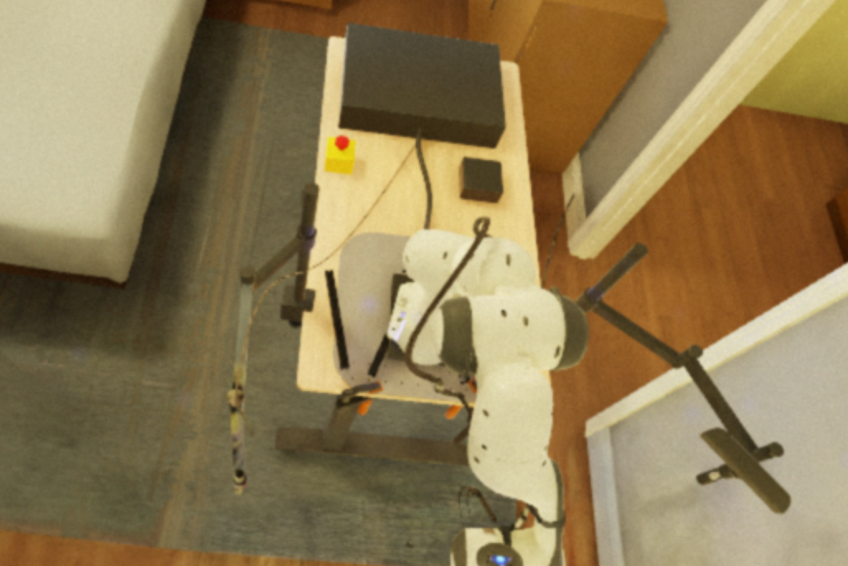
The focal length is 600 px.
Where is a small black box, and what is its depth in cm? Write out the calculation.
Location: (475, 177)
Endpoints: (458, 179), (503, 179)
Apparent span = 503 - 458 = 45 px
True span ≈ 12.6 cm
Depth = focal length × true span / apparent span = 600 × 12.6 / 45 = 168.0 cm
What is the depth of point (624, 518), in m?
2.004
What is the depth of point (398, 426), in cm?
221.4
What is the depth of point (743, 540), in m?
1.495
